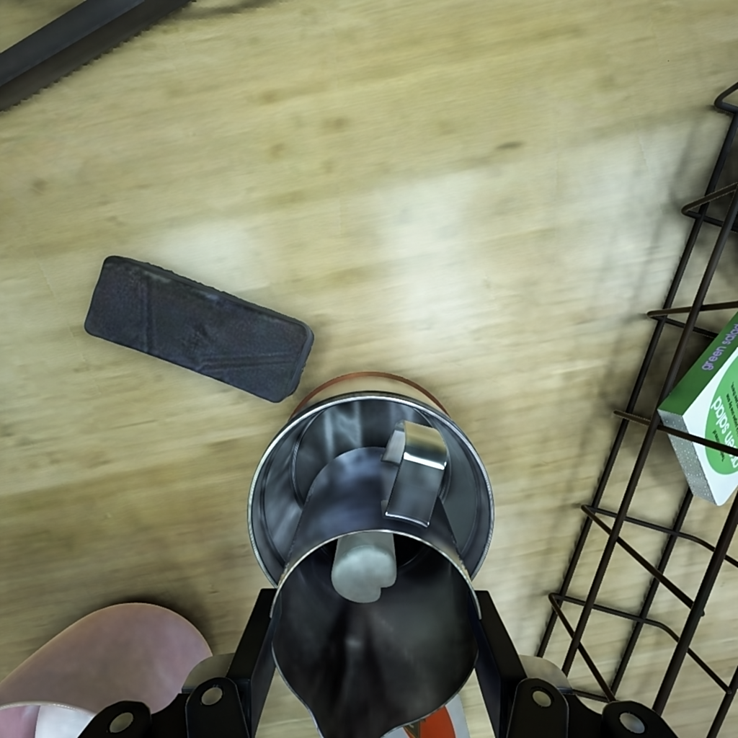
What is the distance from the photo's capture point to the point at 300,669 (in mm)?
137

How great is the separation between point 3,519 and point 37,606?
2.62 inches

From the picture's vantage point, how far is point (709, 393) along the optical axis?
20.4 cm

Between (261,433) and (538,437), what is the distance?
0.615 feet

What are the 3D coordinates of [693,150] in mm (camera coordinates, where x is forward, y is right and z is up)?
(246, 205, 137)

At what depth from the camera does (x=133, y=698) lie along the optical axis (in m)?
0.200

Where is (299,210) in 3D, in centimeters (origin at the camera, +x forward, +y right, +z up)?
(24.9, -4.4, 10.1)

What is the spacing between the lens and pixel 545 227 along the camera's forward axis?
251mm

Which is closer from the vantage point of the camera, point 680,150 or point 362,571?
point 362,571

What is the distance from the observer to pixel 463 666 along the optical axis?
0.431ft

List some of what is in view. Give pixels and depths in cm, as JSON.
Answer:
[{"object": "silver metal pitcher", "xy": [417, 643], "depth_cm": 15.8}, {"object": "black wire rack", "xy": [661, 317], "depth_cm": 25.2}, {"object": "dark grey rectangular block", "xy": [184, 311], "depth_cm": 22.6}]

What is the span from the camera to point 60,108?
0.797 ft

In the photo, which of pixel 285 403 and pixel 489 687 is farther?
pixel 285 403

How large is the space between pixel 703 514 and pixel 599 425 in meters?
0.099

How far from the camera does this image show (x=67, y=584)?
10.82 inches

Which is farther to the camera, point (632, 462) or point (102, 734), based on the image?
point (632, 462)

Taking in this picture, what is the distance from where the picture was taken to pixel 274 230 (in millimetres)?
251

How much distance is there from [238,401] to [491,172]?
22.1cm
